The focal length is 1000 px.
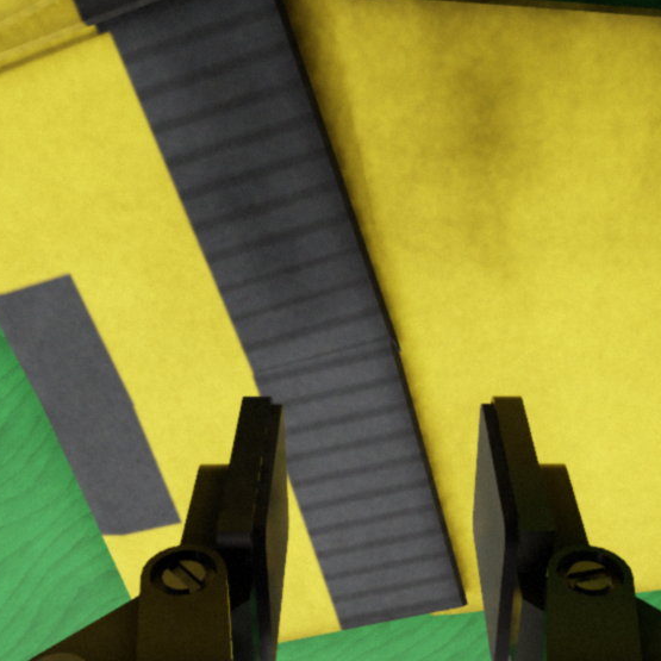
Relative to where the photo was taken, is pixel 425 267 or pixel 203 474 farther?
pixel 425 267

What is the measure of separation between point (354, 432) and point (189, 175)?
0.067 metres

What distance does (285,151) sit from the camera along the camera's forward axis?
0.198 meters

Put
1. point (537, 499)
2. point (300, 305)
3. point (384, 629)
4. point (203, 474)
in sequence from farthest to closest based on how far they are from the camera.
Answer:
point (384, 629) → point (300, 305) → point (203, 474) → point (537, 499)

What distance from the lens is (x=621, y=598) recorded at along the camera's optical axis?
0.441ft

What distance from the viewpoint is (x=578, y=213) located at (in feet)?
0.676

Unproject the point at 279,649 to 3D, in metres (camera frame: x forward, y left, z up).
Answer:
(0.263, 0.014, -0.085)

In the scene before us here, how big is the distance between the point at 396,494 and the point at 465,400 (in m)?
0.028

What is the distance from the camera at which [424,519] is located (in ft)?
0.766

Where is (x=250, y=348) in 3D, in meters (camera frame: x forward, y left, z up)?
(0.217, 0.017, -0.004)

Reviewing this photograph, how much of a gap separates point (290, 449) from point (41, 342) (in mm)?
59

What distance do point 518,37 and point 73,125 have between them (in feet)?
0.286

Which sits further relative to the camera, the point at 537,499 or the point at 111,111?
the point at 111,111

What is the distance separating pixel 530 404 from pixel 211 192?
0.279 ft

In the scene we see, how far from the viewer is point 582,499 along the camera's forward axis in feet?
0.771

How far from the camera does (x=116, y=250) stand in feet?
0.684

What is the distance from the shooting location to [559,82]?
195 mm

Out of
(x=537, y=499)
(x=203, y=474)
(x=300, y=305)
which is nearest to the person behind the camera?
(x=537, y=499)

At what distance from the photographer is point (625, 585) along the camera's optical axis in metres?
0.137

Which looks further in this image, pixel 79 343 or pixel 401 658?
pixel 401 658

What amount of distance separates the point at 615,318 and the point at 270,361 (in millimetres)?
75

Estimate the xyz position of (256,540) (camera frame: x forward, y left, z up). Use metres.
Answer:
(0.148, 0.011, -0.031)

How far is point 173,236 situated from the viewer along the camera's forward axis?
207 millimetres
